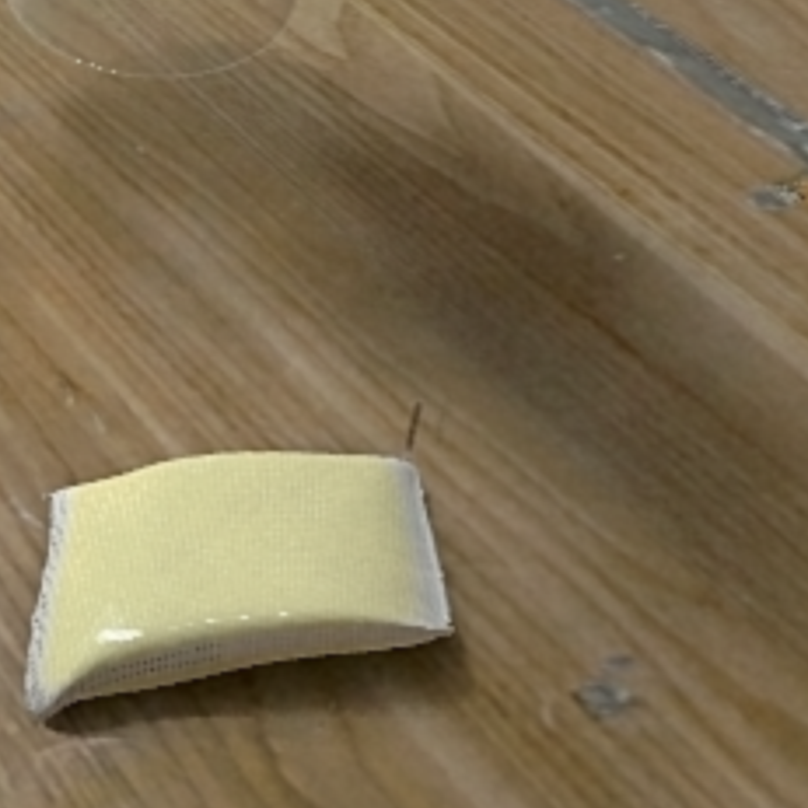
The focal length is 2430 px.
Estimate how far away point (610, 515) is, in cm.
65.4
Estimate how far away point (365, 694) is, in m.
0.60
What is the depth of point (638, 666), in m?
0.61
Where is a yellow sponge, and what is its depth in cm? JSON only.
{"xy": [306, 564], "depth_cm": 60.0}
